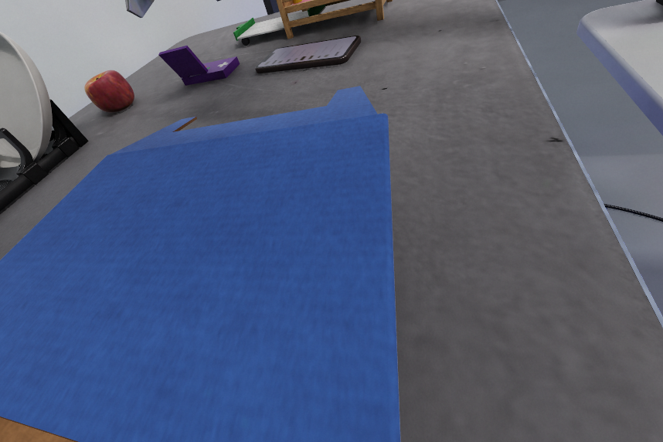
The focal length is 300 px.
Nearer to the end effector: pixel 358,174 or the phone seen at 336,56?
=> pixel 358,174
Pixel 450,181 is the target. How far do I shift sideways and vertically to align?
=> 0.109 m to the right / 0.067 m up
What is the distance that the fingertips are from pixel 515,283?
=> 0.124 m
